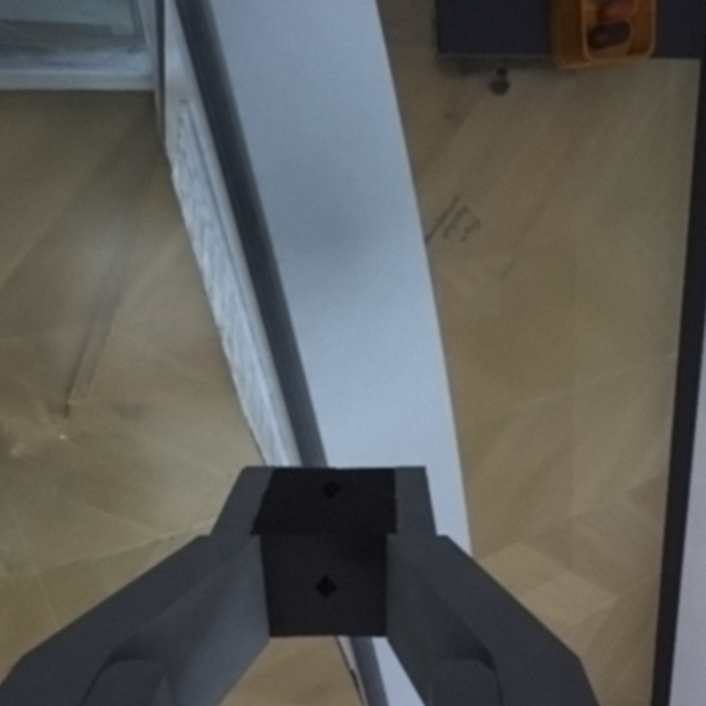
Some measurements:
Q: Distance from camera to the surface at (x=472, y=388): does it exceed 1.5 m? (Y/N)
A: N
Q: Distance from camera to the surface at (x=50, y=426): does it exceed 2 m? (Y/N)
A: N
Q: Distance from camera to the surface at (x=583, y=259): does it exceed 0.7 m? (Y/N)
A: Y
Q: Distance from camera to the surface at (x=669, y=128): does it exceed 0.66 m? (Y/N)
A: Y
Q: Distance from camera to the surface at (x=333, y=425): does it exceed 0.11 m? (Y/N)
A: Y
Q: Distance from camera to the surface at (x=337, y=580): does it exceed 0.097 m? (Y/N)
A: N
